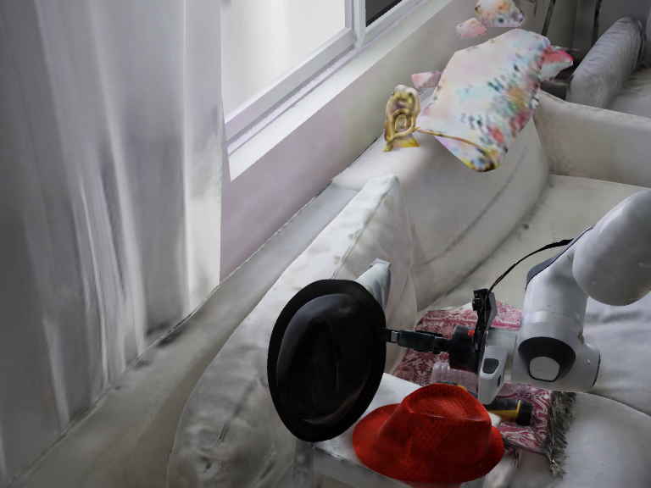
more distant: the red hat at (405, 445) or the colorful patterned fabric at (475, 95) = colorful patterned fabric
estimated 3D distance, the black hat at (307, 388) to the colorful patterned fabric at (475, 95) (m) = 1.20
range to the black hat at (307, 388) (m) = 1.57
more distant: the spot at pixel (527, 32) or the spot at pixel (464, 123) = spot at pixel (527, 32)
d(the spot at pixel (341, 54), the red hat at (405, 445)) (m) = 1.35
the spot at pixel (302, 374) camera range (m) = 1.57
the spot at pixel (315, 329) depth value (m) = 1.54
